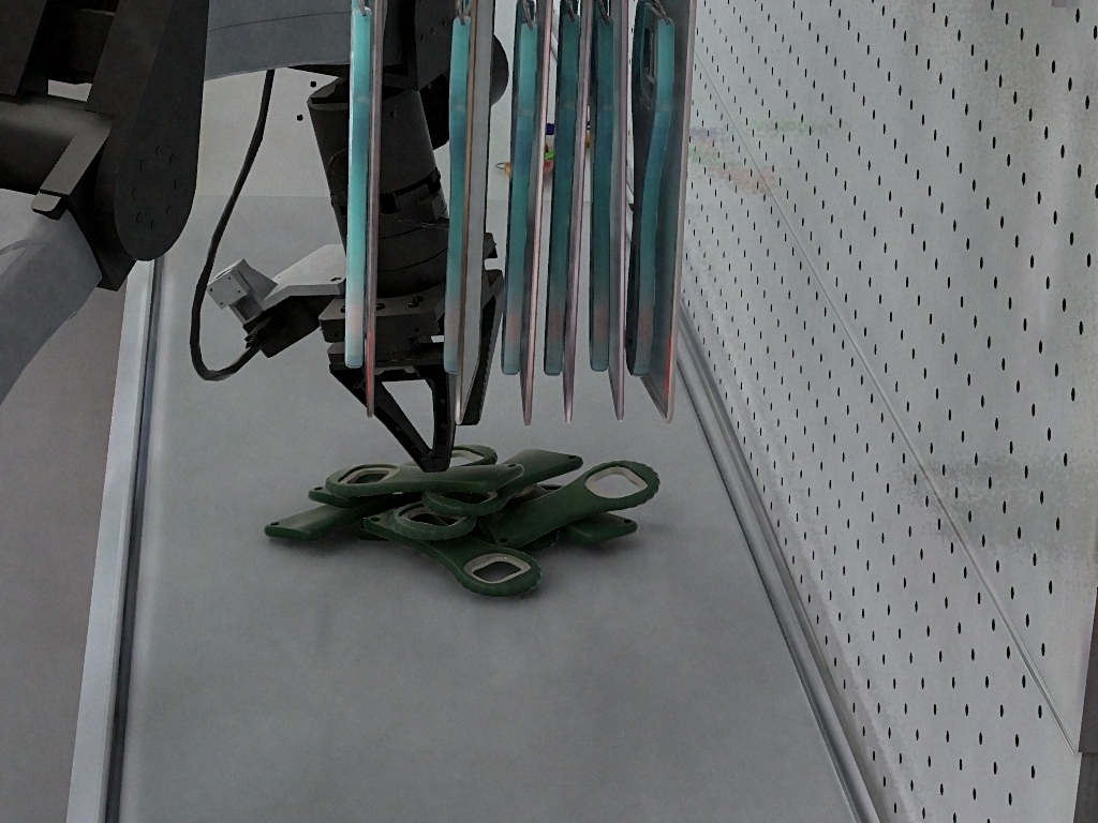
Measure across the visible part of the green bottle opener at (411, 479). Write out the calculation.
Physical span ~ 10.6 cm
Edge pixels: (325, 479), (514, 479)
Apparent span = 514 - 325 = 189 px
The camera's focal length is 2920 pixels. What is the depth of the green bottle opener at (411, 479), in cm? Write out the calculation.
Depth = focal length * physical span / apparent span = 2920 * 10.6 / 189 = 163.8 cm
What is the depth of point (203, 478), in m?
1.643
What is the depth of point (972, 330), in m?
1.184
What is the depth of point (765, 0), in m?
1.678
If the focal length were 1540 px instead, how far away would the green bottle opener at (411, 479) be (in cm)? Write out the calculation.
Depth = focal length * physical span / apparent span = 1540 * 10.6 / 189 = 86.4 cm
